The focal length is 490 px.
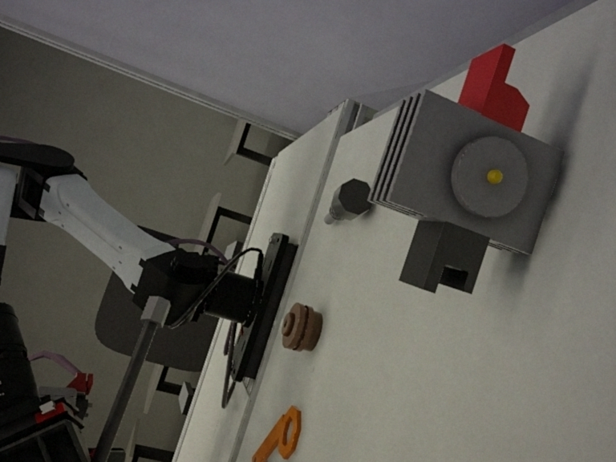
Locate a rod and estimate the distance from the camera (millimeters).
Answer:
(111,427), 410 millimeters

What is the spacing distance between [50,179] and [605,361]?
661mm

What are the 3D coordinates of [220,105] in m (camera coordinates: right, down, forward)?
(-0.156, -0.223, 0.867)

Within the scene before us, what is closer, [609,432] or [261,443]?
[609,432]

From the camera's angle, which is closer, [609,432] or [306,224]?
[609,432]

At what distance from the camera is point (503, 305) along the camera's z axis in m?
0.240

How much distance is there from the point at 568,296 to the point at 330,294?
29.2 cm

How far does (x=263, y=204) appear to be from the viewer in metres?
1.014

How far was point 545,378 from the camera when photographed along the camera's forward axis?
202 millimetres

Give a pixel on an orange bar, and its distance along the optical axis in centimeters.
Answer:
(265, 448), 49.6 centimeters

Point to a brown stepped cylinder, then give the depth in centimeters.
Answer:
[305, 325], 46.4 centimeters

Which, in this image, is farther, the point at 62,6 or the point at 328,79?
the point at 62,6

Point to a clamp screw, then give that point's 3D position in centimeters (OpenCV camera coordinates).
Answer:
[351,198], at (3.9, -2.9, 43.9)

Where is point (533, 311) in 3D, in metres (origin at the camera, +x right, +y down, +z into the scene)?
(0.102, 0.036, 0.220)

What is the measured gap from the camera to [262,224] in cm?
94.1

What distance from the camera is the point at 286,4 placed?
452 mm

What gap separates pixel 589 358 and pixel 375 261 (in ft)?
0.737

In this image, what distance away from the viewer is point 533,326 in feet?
0.712

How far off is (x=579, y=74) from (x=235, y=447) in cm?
55.3

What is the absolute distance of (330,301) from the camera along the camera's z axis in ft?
1.559

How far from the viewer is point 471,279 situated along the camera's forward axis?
0.224 metres
